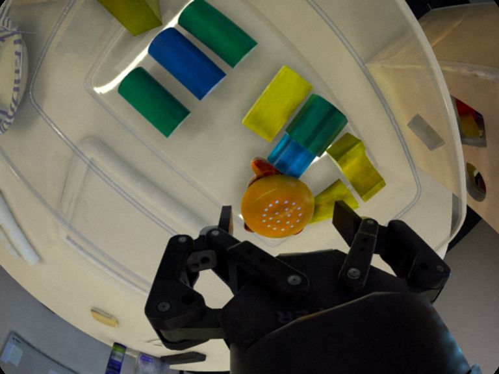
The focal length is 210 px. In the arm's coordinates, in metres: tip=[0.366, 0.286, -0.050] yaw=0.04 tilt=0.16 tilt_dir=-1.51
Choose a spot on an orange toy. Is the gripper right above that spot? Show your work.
Orange toy: pixel (269, 217)
Spot straight below the gripper: (280, 202)
Offset right in the image ≈ -0.010 m
Offset up in the image ≈ -0.016 m
Image right, in the arm's axes = (cos(yaw), sin(yaw)) = (cos(0.04), sin(0.04)) = (0.999, 0.040)
Image up, in the arm's axes = (-sin(yaw), cos(yaw)) = (-0.040, 0.999)
Move = offset right * image right + offset up * image up = -0.010 * (0.999, 0.040) + (-0.016) * (-0.040, 0.999) = (-0.009, -0.016) m
New position = tip + move = (0.366, 0.286) + (-0.009, -0.016) = (0.357, 0.270) m
Distance to move = sqrt((-0.009)^2 + (-0.016)^2) = 0.018 m
Lined up (within 0.02 m)? 0.018 < 0.02, so yes
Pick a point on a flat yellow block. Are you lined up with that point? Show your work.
Flat yellow block: pixel (262, 118)
Spot straight below the gripper: (280, 202)
Offset right in the image ≈ -0.014 m
Offset up in the image ≈ 0.070 m
Image right, in the arm's axes = (cos(yaw), sin(yaw)) = (cos(0.04), sin(0.04)) = (0.999, 0.040)
Image up, in the arm's axes = (-sin(yaw), cos(yaw)) = (-0.040, 0.999)
Move = offset right * image right + offset up * image up = -0.014 * (0.999, 0.040) + 0.070 * (-0.040, 0.999) = (-0.017, 0.069) m
New position = tip + move = (0.366, 0.286) + (-0.017, 0.069) = (0.349, 0.355) m
Distance to move = sqrt((-0.017)^2 + 0.069^2) = 0.071 m
Lined up (within 0.02 m)? 0.071 >= 0.02, so no
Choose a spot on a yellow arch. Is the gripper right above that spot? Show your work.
Yellow arch: pixel (359, 180)
Spot straight below the gripper: (280, 202)
Offset right in the image ≈ 0.081 m
Offset up in the image ≈ 0.013 m
Image right, in the arm's axes = (cos(yaw), sin(yaw)) = (cos(0.04), sin(0.04)) = (0.999, 0.040)
Image up, in the arm's axes = (-sin(yaw), cos(yaw)) = (-0.040, 0.999)
Move = offset right * image right + offset up * image up = 0.081 * (0.999, 0.040) + 0.013 * (-0.040, 0.999) = (0.080, 0.016) m
New position = tip + move = (0.366, 0.286) + (0.080, 0.016) = (0.446, 0.302) m
Distance to move = sqrt(0.080^2 + 0.016^2) = 0.082 m
Lined up (within 0.02 m)? 0.082 >= 0.02, so no
